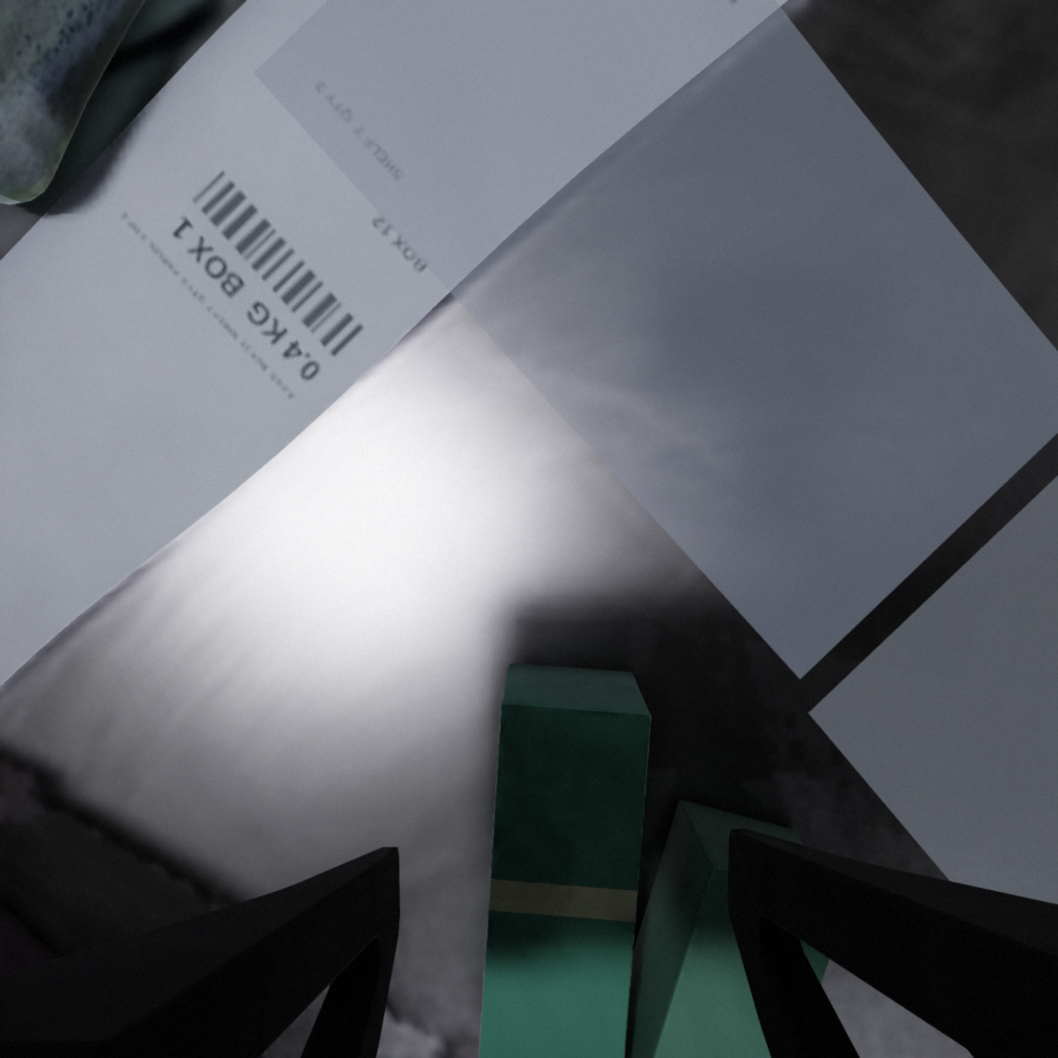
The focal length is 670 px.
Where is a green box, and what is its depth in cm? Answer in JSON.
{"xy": [582, 988], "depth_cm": 14.1}
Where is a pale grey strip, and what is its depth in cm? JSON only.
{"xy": [764, 203], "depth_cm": 15.3}
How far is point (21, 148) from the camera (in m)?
0.140
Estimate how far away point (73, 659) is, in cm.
16.9
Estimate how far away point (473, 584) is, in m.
0.167
